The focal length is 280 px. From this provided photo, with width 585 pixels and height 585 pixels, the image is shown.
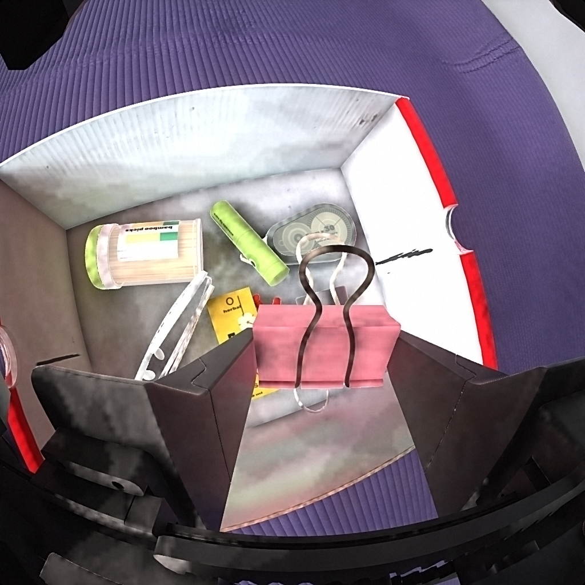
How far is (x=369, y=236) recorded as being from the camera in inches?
9.46

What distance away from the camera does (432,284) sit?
0.601 ft

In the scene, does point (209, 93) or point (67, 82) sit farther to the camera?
point (67, 82)

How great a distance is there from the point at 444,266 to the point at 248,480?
7.01 inches

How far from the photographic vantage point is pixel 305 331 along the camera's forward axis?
0.300 ft

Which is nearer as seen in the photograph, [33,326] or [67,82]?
[33,326]

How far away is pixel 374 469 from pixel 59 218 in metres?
0.26

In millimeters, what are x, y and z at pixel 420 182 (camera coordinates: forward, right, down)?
(166, 85, -73)

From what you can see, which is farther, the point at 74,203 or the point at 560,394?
the point at 74,203

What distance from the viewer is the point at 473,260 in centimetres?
14.9

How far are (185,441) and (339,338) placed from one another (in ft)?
0.20

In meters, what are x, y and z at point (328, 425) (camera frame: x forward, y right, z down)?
(0.177, 0.025, 0.090)

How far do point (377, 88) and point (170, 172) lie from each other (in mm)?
282

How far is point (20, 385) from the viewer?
3.40 inches

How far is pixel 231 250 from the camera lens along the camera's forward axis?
21.4 cm

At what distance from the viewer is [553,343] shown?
31.9 cm

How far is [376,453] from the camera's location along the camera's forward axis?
0.428 feet

